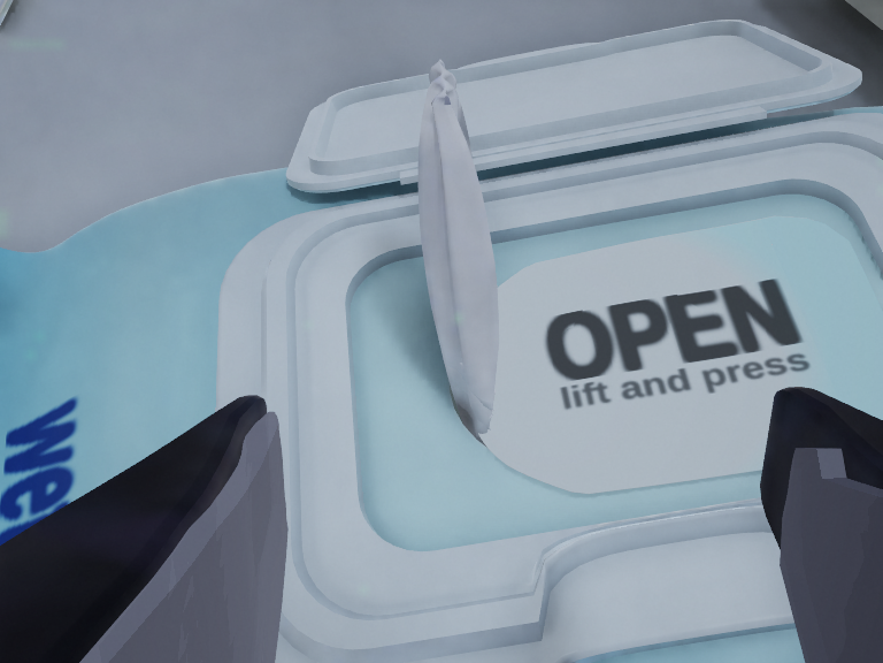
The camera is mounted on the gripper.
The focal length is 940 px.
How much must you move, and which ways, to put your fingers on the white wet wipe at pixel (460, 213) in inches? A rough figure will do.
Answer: left 0, up 0, forward 2
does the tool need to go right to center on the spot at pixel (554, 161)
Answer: Yep.
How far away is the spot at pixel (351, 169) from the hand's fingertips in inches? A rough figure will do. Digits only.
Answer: 4
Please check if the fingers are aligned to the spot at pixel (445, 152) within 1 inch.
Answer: Yep.
